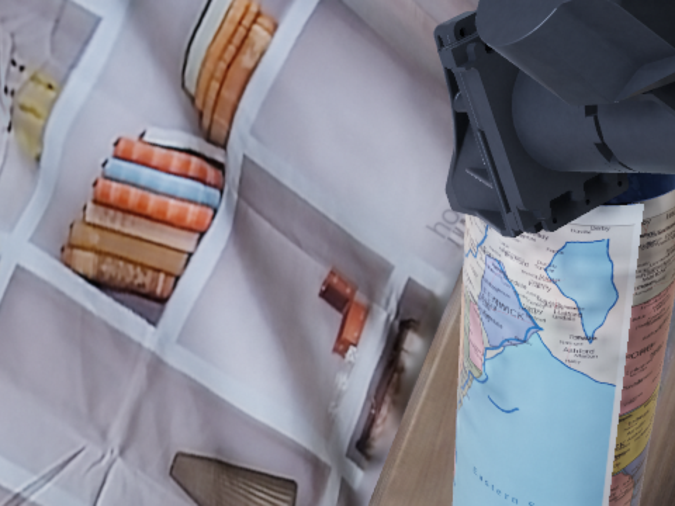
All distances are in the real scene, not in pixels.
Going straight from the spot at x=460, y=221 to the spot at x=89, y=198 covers 0.36 m.
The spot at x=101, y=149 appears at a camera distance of 1.42 m.
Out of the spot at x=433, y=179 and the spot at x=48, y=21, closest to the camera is the spot at x=48, y=21.
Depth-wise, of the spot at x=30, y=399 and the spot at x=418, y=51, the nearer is the spot at x=30, y=399.
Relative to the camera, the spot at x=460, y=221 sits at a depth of 1.61 m.
